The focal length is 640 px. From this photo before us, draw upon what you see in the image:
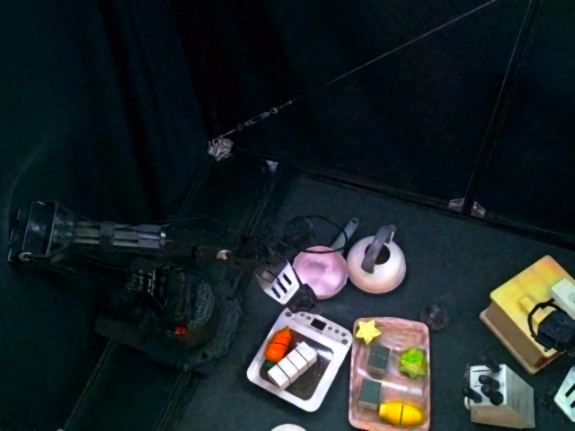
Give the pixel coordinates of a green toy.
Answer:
(412, 365)

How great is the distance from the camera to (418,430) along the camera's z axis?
45.77 inches

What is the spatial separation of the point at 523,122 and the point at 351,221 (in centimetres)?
41.3

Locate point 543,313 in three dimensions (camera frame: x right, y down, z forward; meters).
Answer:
(0.462, 0.178, 1.149)

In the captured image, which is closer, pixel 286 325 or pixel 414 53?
pixel 414 53

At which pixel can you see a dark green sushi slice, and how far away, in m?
[375,366], 1.202 m

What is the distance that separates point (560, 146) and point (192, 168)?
30.64 inches

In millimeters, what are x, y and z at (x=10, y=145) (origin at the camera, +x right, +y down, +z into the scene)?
(-382, -96, 875)

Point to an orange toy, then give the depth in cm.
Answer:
[274,353], 119.5 cm

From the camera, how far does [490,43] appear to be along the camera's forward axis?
1.01 meters

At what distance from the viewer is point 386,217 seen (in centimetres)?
141.6

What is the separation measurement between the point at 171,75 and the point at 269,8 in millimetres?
242

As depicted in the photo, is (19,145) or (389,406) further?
(389,406)

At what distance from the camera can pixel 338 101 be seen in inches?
49.45

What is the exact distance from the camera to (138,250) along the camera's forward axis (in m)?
1.00

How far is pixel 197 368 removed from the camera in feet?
4.06

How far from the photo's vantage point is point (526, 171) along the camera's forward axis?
123.1 centimetres

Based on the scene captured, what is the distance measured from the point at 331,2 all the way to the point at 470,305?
0.66m

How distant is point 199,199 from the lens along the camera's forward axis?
1472 mm

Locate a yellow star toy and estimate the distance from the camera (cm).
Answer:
[366,330], 124.5 cm

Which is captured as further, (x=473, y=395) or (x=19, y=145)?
(x=473, y=395)
